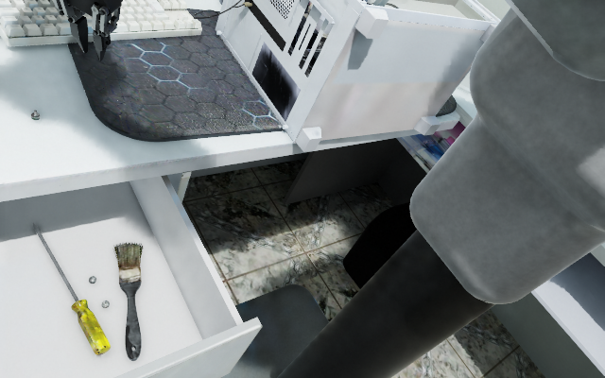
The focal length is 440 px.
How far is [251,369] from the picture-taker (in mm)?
1070

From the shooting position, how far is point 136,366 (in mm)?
629

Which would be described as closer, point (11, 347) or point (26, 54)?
point (11, 347)

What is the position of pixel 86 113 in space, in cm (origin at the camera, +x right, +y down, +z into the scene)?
(-32.1, -11.2, 65.3)

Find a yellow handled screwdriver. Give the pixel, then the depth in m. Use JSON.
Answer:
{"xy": [88, 318], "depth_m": 0.623}

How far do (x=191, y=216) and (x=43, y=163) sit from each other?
1.08 m

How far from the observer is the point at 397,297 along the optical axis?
0.56 m

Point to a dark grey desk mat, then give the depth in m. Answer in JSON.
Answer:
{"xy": [177, 109], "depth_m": 0.734}

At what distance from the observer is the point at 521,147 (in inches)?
13.26

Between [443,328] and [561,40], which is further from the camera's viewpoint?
[443,328]

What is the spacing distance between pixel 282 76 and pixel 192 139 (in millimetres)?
208

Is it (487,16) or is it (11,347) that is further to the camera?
(487,16)

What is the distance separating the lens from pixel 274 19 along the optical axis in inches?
30.96

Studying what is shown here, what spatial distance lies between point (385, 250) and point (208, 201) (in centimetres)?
69.8

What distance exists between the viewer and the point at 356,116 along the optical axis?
2.741 feet

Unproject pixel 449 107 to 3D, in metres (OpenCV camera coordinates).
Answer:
(0.379, -0.211, 1.134)

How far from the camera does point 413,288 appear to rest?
0.54 meters

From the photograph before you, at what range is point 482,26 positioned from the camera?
2.680 ft

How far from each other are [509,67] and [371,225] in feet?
4.24

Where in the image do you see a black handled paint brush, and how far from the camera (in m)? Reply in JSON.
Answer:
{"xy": [128, 286], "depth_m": 0.691}
